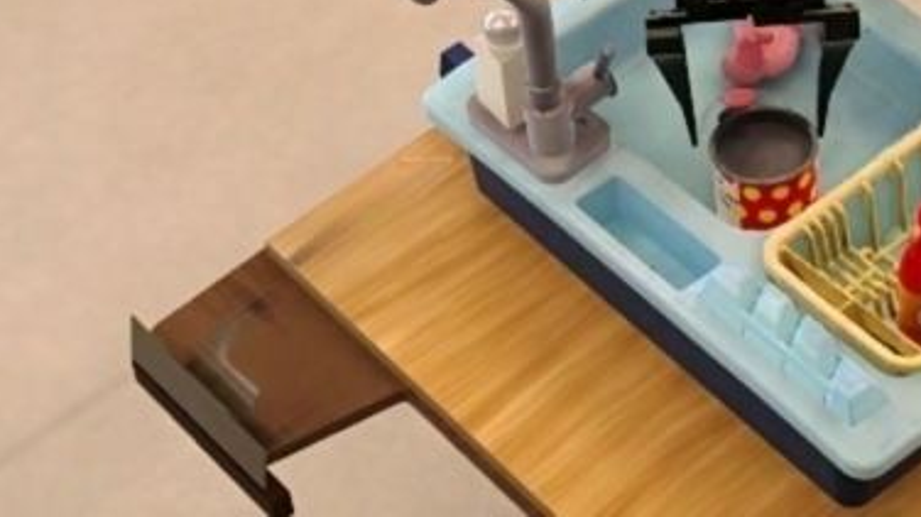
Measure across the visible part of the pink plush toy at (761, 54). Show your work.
Actual size ≈ 4.5 cm
Edge pixels: (727, 51), (796, 57)
Size in the image = √((796 - 727)² + (57 - 51)²) = 69 px
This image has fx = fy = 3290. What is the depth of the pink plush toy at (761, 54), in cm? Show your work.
Depth = focal length · actual size / size in the image = 3290 · 4.5 / 69 = 214.6 cm
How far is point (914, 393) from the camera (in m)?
1.848
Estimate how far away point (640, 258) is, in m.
1.986
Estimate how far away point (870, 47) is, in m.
2.055
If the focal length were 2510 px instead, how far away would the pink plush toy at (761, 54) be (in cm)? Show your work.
Depth = focal length · actual size / size in the image = 2510 · 4.5 / 69 = 163.7 cm
